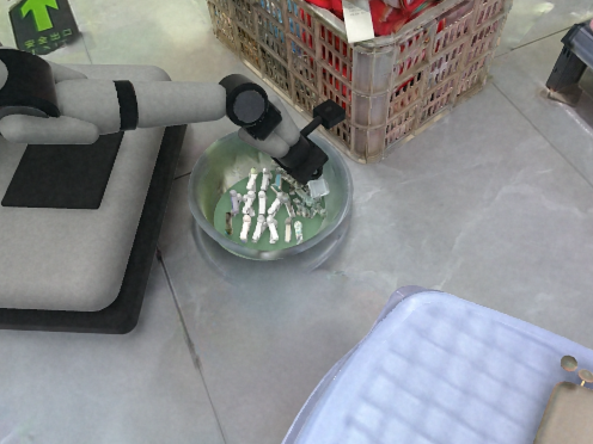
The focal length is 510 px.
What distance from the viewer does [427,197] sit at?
3.183 feet

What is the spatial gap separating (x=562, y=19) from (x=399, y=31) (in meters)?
0.701

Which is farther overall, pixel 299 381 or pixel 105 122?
pixel 299 381

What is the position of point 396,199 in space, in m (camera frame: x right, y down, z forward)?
(0.193, -0.043, 0.972)

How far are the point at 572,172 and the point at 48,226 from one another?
93.8 centimetres

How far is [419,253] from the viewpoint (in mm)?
909

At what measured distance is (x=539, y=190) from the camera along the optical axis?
0.963m

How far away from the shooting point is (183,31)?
1274 millimetres

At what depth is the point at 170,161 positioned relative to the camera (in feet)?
3.087

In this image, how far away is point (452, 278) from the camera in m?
0.880

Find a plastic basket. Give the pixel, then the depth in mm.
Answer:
(370, 149), 995 mm

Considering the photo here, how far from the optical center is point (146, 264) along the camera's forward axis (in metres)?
0.842

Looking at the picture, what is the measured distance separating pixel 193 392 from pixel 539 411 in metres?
0.599

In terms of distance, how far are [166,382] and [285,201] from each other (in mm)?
374

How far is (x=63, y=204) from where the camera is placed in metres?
0.769

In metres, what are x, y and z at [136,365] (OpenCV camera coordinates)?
(-0.258, 0.233, 0.838)

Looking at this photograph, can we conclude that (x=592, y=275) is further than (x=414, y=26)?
Yes

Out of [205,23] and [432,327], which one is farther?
[205,23]
